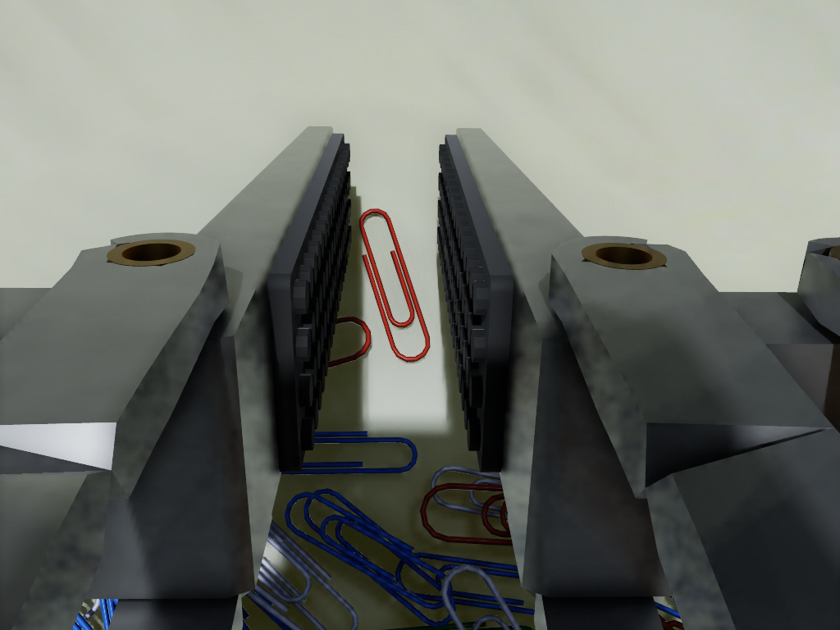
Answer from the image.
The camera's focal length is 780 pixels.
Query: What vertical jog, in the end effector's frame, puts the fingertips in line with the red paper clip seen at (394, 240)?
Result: You'd move 0.012 metres down.
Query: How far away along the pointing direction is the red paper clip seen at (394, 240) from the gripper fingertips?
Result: 0.013 metres from the fingertips.
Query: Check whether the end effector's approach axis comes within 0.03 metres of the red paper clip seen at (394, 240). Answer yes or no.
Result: yes
